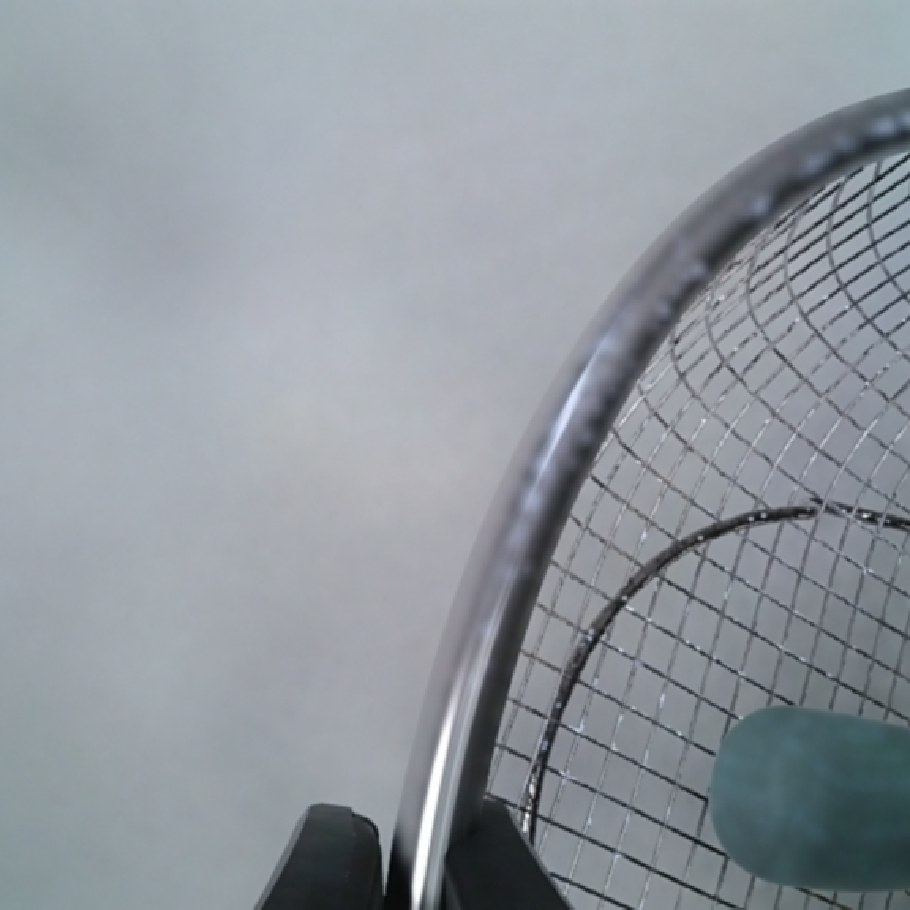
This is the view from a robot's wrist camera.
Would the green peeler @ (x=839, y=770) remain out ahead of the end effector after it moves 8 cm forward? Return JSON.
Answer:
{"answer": false}
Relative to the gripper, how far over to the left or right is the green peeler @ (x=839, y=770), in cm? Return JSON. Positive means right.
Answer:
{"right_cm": 5.8}
